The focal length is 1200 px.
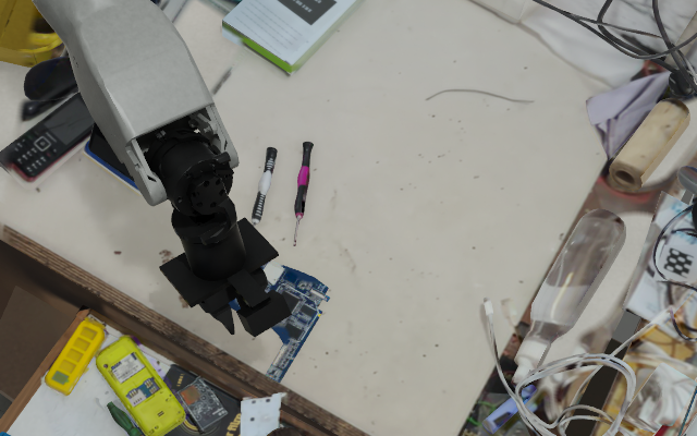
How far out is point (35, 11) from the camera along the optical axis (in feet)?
4.87

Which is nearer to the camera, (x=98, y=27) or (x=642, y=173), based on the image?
(x=98, y=27)

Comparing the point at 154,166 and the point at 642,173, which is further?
the point at 642,173

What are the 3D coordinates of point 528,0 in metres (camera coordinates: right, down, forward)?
(0.232, -0.280, 1.540)

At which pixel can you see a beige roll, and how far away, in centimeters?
(642, 161), 140.6 centimeters

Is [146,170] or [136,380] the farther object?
[136,380]

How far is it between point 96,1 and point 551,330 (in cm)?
59.2

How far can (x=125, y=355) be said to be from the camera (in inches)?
50.12

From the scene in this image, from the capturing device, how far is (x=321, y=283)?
1345 mm

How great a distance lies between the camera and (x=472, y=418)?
1.28 meters

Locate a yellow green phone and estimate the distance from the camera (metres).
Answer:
(156, 414), 1.247 metres

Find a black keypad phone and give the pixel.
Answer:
(53, 148)

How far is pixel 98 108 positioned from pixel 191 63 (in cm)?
9.5

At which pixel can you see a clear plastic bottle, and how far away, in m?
(566, 303), 1.303 m

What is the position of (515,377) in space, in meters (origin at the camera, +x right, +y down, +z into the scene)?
(0.179, 0.171, 1.282)

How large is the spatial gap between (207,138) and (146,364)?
0.29 meters

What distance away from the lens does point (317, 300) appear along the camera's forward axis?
1.33 meters

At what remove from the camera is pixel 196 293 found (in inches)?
45.78

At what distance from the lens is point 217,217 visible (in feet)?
3.73

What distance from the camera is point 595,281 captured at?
52.17 inches

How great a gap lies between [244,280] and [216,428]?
201mm
